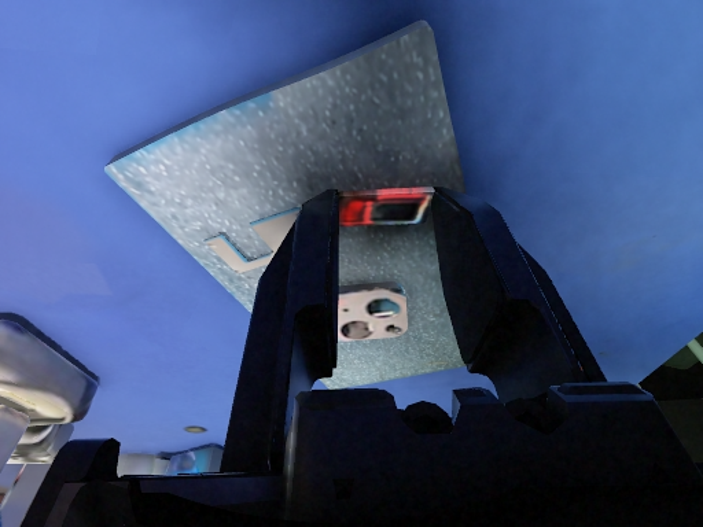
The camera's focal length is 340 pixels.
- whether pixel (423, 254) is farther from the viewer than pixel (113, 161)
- Yes.
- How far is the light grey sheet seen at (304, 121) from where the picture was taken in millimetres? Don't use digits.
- Ninety-three millimetres.
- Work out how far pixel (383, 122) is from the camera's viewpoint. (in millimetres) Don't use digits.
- Ninety-five millimetres.
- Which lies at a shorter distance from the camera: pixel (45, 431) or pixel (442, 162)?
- Pixel (442, 162).
